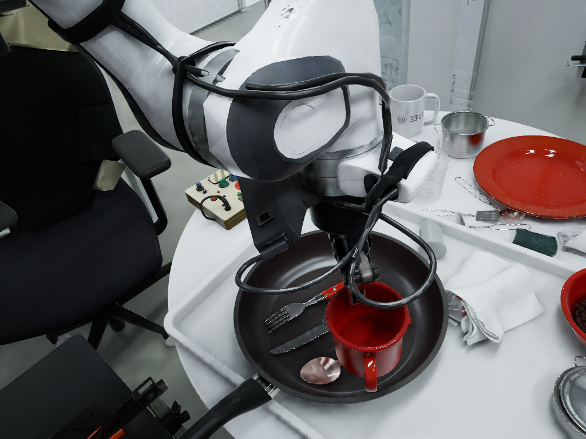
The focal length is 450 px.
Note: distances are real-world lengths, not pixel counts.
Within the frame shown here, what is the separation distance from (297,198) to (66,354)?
48.0cm

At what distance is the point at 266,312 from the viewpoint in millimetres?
736

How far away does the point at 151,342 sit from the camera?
161.7 centimetres

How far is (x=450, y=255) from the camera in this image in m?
0.783

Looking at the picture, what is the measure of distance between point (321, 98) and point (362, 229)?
168mm

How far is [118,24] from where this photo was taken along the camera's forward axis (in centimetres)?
32.3

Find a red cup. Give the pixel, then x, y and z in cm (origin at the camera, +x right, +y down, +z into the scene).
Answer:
(376, 341), at (10.5, 15.2, 56.7)

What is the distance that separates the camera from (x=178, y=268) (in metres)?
0.851

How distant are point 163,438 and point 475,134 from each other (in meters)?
0.785

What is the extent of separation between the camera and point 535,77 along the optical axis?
167.8 cm

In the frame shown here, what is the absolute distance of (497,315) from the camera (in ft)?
2.138

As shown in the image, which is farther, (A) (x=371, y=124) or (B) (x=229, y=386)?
(B) (x=229, y=386)

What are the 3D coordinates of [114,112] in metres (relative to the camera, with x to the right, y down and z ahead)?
(-0.568, -0.342, 1.449)

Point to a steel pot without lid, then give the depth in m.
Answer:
[470,137], 0.939 m

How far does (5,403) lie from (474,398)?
2.098 feet

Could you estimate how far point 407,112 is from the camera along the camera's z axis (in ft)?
3.348

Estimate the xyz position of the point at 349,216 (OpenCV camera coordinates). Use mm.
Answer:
(55, -2, 437)

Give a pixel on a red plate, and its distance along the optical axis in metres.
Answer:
(505,167), 0.939 metres

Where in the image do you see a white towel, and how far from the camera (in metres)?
(494, 302), 0.645 metres

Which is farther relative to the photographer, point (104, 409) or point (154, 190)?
point (154, 190)

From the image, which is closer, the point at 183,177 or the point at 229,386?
the point at 229,386
